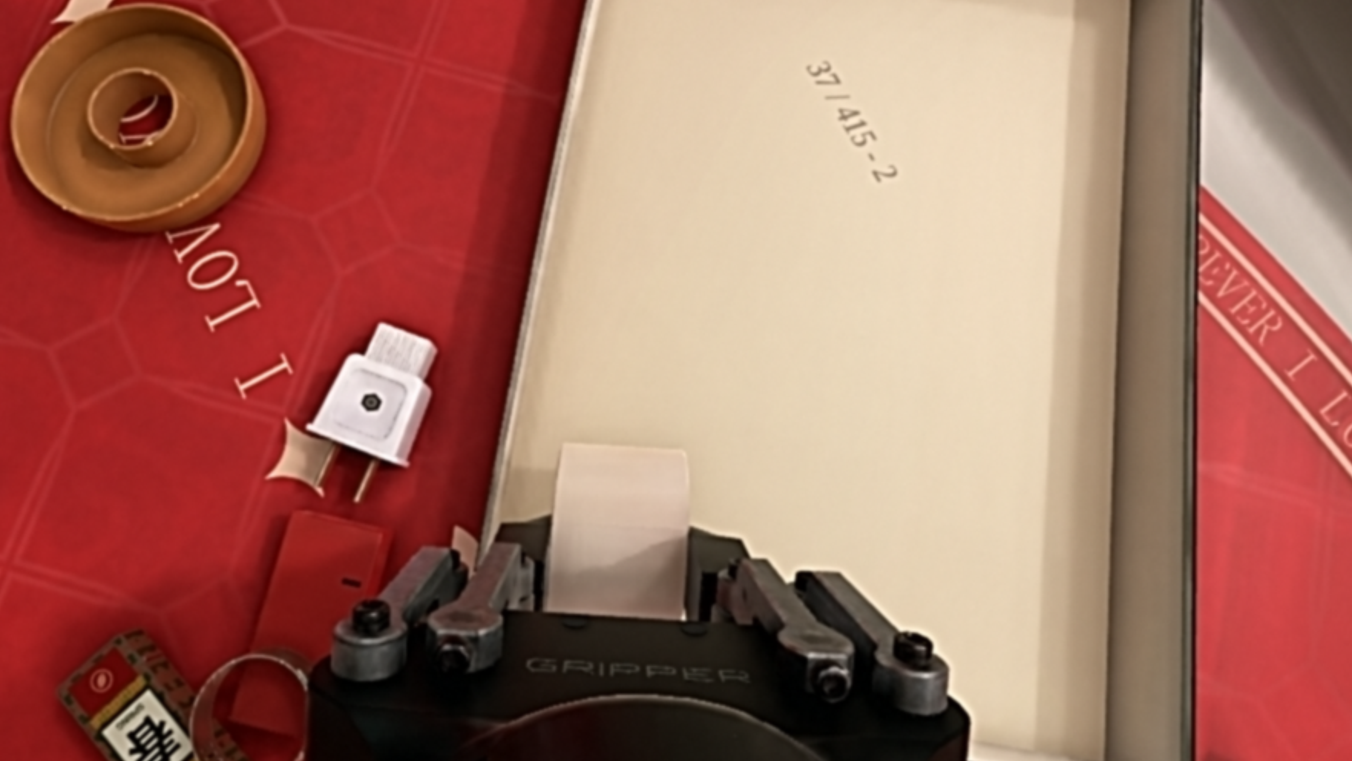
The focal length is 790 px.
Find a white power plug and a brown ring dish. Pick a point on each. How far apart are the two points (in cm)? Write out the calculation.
White power plug: pixel (388, 382), depth ~ 25.8 cm
Brown ring dish: pixel (166, 51), depth ~ 30.1 cm
Offset across the image ~ 15.6 cm
Depth offset = 30.1 - 25.8 = 4.3 cm
Straight-line distance = sqrt(offset across the image**2 + depth offset**2) = sqrt(15.6**2 + 4.3**2) = 16.2 cm
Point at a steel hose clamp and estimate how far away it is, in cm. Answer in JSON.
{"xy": [201, 732], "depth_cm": 23.1}
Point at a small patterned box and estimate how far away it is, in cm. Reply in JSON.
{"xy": [134, 691], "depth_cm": 24.2}
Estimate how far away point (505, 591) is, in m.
0.14
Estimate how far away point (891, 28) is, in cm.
30.9
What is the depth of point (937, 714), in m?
0.11
